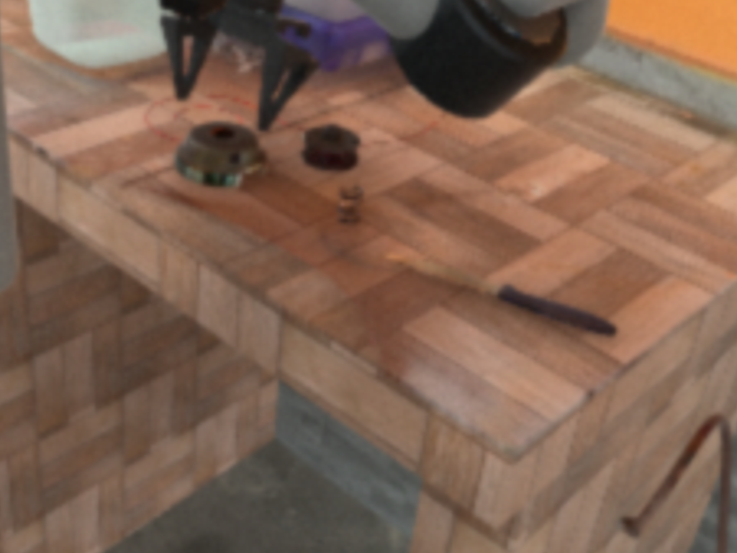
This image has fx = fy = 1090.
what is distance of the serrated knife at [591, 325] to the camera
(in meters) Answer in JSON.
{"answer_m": 0.852}
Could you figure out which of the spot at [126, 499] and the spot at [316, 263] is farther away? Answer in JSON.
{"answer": "spot at [126, 499]"}
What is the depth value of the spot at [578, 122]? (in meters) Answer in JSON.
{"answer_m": 1.193}
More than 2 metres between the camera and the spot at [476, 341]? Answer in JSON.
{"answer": false}
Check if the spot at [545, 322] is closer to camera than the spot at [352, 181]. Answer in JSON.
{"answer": true}
